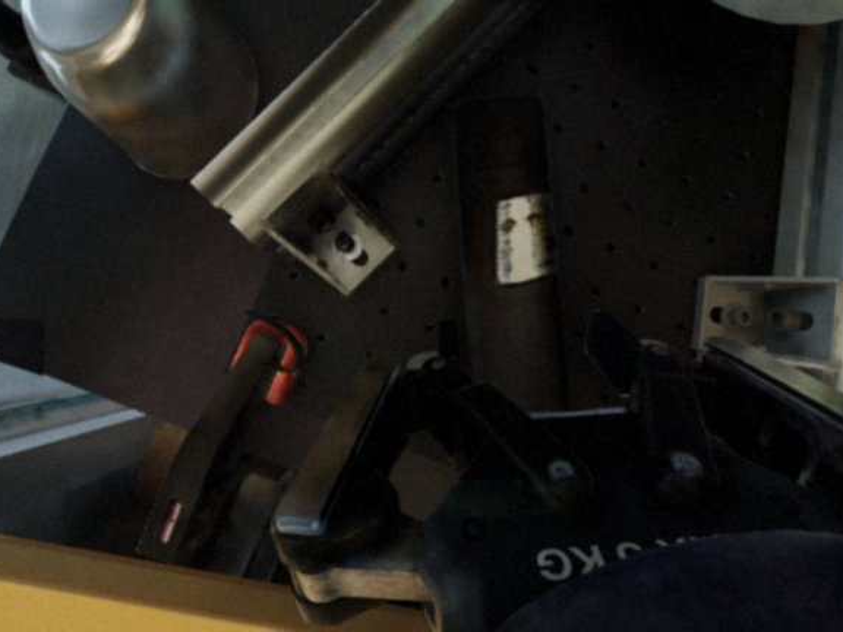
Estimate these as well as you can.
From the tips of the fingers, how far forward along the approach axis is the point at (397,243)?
2.9 centimeters
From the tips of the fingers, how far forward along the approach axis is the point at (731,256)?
3.2 centimeters
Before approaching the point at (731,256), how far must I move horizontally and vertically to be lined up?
right by 12.3 centimeters; up by 2.6 centimeters
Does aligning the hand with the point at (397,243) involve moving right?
no
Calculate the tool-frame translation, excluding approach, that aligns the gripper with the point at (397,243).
left by 5.9 centimeters; up by 3.6 centimeters
